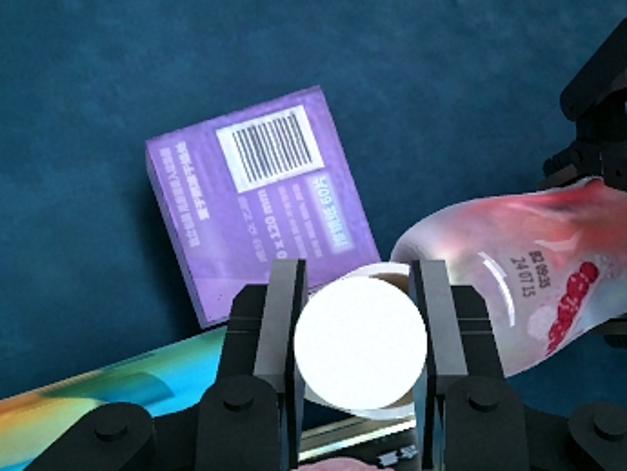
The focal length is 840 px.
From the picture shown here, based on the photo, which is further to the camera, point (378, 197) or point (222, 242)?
point (378, 197)

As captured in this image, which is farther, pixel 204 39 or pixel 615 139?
pixel 204 39

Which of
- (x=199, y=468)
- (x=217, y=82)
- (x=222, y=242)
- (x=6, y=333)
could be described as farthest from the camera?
(x=217, y=82)

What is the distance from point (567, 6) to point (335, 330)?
0.307 meters

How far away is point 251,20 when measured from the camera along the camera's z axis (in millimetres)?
359

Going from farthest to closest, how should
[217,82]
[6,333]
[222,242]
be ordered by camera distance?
[217,82] > [6,333] > [222,242]

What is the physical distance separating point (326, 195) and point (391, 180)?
0.063 m

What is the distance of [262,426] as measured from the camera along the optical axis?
0.126 m

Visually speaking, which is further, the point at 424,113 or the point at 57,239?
the point at 424,113

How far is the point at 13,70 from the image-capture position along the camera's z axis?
0.339 metres

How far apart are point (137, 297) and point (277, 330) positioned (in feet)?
0.645

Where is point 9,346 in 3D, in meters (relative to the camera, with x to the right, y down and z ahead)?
(-0.114, 0.042, 0.323)

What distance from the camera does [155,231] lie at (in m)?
0.339

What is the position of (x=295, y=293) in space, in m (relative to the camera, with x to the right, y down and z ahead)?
(-0.003, 0.011, 0.157)

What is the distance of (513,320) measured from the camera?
0.954 ft

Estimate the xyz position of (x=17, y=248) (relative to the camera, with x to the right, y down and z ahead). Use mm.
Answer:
(-114, 5, 329)

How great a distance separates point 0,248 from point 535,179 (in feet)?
0.735

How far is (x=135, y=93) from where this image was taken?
1.134 ft

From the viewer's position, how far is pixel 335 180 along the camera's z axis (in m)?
0.305

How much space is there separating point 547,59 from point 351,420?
7.28 inches

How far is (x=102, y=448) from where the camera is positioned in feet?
0.406

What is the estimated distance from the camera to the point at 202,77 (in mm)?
351

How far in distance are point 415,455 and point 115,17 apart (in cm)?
21.0
